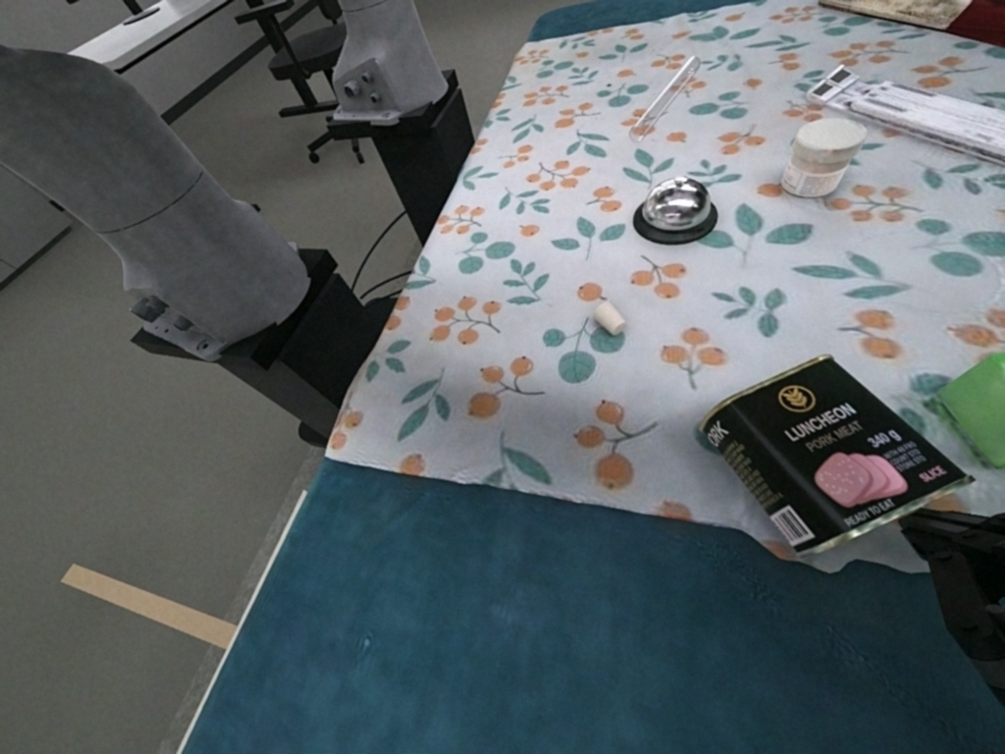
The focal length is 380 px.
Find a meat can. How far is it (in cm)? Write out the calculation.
Position in the image: (853, 459)
Edge pixels: (762, 507), (890, 408)
Span in pixels = sqrt((890 - 762)**2 + (507 - 408)**2) = 162 px
Real span ~ 9.3 cm
Depth = focal length * real span / span in pixels = 380 * 9.3 / 162 = 21.8 cm
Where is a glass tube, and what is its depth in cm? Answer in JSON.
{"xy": [639, 127], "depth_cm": 49.7}
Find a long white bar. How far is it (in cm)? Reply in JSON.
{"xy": [844, 88], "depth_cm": 46.6}
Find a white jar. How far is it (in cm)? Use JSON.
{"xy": [801, 172], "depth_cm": 38.1}
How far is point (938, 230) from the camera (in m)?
0.342
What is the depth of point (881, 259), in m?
0.339
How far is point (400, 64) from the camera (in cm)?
62.2
